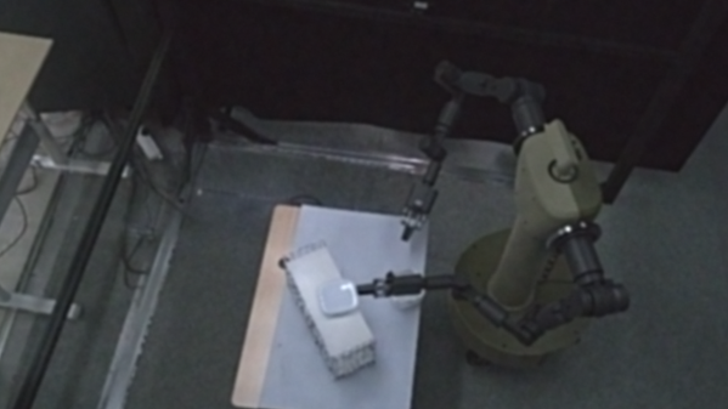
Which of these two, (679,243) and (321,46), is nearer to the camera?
(321,46)

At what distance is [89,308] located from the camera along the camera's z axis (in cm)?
327.5

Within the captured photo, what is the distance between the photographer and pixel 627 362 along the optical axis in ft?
10.387

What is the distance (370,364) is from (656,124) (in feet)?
5.204

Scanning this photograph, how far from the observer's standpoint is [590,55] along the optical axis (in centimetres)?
291.2

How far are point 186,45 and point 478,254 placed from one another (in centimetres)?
154.4

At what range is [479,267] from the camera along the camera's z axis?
3.000 metres

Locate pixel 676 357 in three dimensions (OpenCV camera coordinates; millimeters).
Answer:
(1386, 679, 3179)

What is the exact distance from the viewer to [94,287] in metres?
3.330

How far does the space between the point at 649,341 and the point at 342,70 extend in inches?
72.06

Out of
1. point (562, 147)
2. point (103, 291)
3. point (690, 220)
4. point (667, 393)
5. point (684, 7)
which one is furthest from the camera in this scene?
point (690, 220)

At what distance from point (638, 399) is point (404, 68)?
1.742 meters

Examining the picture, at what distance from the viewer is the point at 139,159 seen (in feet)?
11.957

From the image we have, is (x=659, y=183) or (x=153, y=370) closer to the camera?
(x=153, y=370)

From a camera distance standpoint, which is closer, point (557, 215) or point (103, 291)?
point (557, 215)

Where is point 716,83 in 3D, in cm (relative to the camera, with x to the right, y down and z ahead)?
(140.1, -48.2, 287.9)

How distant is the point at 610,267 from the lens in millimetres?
3405

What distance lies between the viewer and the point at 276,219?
282.6 centimetres

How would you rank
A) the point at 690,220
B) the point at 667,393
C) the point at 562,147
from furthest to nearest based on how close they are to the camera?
the point at 690,220, the point at 667,393, the point at 562,147

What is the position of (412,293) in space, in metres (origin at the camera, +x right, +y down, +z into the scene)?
(0.164, 0.297, 2.430)

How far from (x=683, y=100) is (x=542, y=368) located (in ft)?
4.218

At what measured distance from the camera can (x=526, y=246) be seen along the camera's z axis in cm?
248.0

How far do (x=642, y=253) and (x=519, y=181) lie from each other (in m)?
1.439
